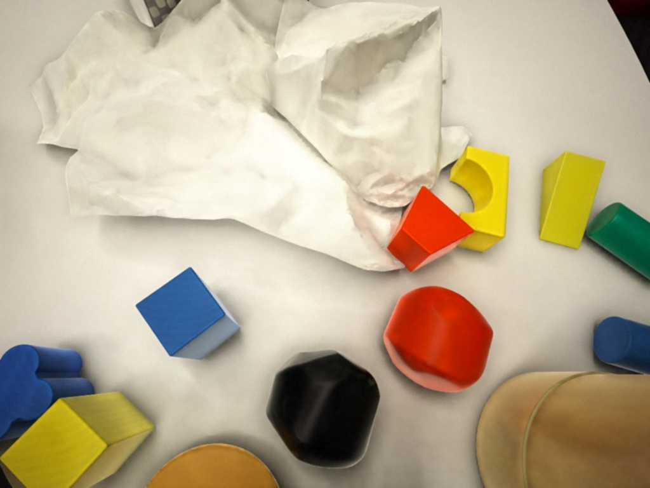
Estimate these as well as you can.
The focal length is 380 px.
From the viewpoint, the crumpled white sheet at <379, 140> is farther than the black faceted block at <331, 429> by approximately five centimetres.
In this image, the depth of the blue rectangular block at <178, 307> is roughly seventeen centimetres.
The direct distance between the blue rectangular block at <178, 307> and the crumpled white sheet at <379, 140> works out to fourteen centimetres.
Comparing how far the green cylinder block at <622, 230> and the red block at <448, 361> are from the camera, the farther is the green cylinder block.
